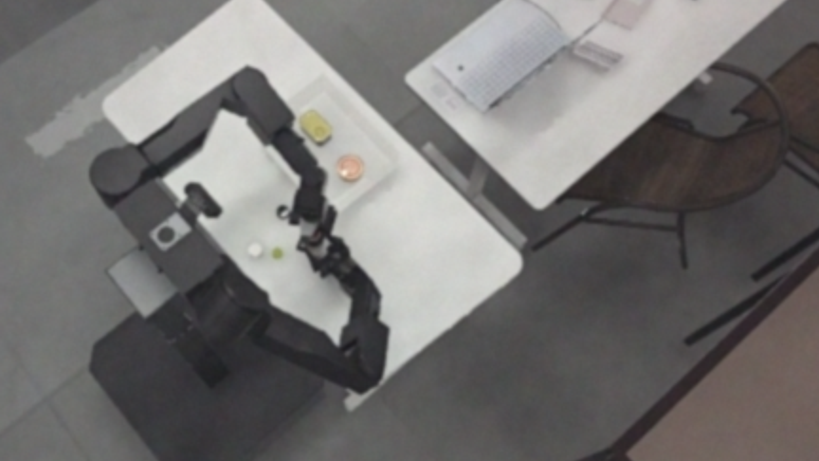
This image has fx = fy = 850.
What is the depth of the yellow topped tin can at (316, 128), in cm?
248.1
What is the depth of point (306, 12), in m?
3.52
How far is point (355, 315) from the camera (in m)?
2.10
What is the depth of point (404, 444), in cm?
290.7
